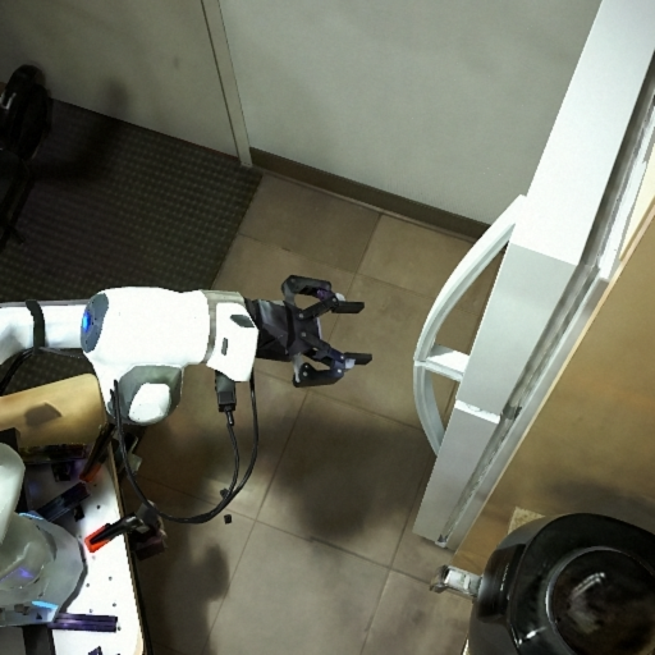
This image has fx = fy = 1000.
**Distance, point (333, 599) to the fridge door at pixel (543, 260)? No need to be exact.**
6 ft.

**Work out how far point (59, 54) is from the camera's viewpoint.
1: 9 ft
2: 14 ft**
1

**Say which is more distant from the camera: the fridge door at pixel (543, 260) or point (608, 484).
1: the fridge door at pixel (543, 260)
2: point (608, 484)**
2

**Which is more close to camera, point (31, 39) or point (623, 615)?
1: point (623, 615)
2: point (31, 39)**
1

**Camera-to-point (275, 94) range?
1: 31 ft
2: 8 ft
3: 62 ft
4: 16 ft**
2

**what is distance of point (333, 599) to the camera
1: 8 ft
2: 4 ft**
1

